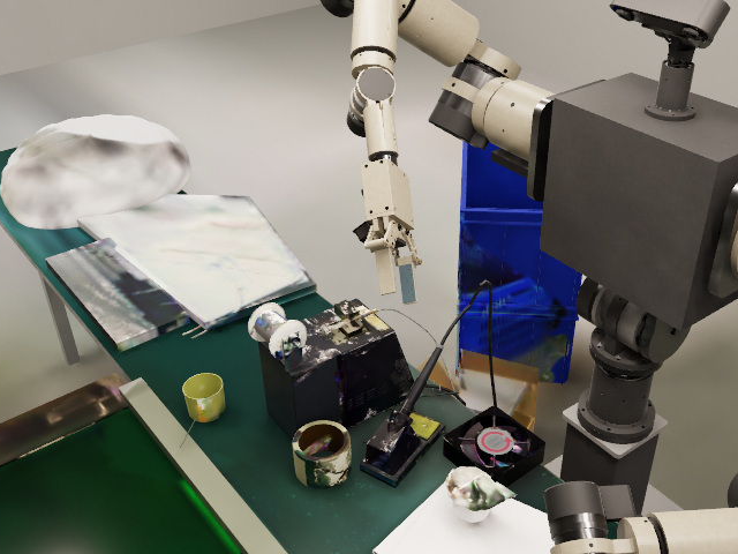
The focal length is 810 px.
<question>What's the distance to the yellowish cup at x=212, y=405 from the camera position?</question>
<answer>4.6 feet, roughly.</answer>
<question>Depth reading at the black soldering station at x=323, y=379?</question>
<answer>The camera is 4.3 feet from the black soldering station at x=323, y=379.</answer>
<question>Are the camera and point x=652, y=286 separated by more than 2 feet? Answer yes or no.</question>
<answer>Yes.</answer>
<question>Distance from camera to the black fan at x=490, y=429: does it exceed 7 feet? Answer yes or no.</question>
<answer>No.</answer>
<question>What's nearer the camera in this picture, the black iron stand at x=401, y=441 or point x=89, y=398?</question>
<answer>Should be the black iron stand at x=401, y=441.</answer>
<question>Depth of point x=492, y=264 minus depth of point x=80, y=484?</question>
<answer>The gap is 3.4 feet.</answer>
